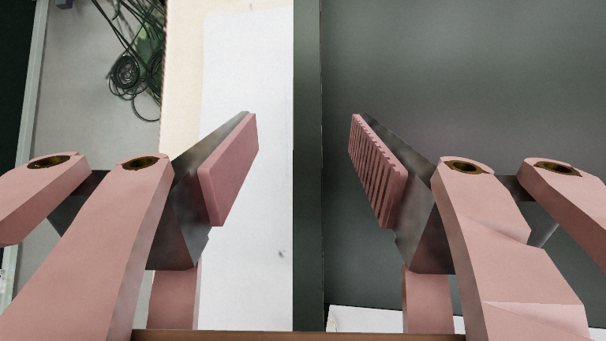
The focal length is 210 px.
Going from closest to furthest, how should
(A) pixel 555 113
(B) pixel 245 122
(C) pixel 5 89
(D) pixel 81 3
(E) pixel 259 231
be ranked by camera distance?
1. (B) pixel 245 122
2. (A) pixel 555 113
3. (E) pixel 259 231
4. (C) pixel 5 89
5. (D) pixel 81 3

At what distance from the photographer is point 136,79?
111.0cm

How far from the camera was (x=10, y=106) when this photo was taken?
1.131 metres

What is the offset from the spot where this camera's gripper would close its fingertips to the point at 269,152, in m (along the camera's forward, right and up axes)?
(0.190, -0.047, 0.005)

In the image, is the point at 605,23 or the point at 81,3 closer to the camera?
the point at 605,23

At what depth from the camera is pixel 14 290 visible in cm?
113.2

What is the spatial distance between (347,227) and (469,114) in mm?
100

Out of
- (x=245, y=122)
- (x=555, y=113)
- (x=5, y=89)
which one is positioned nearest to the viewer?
(x=245, y=122)

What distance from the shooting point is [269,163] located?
0.972 ft

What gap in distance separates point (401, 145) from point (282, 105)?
0.846 ft

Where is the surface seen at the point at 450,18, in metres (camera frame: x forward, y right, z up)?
(0.134, 0.093, 0.096)

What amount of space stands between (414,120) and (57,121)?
5.934ft

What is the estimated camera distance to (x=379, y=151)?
0.211 feet

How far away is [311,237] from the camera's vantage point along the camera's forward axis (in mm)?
101

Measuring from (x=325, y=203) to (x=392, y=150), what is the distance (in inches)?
3.04

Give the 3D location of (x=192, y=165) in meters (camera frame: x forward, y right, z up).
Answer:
(0.053, -0.027, 0.001)

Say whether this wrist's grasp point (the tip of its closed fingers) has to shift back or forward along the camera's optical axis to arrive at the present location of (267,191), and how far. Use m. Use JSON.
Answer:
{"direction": "forward", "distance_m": 0.186}

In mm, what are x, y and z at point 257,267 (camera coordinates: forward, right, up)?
(286, -61, -131)

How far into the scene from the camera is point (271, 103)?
304 mm

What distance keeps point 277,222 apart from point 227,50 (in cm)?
26.9

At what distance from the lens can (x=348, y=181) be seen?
13.3cm

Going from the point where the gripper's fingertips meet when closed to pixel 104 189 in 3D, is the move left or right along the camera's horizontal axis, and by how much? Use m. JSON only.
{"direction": "left", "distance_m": 0.032}

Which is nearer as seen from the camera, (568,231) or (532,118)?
(568,231)

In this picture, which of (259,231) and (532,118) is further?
(259,231)

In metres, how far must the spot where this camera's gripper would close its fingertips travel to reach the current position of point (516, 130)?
0.124

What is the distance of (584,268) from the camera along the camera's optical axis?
111 millimetres

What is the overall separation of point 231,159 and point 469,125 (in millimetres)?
137
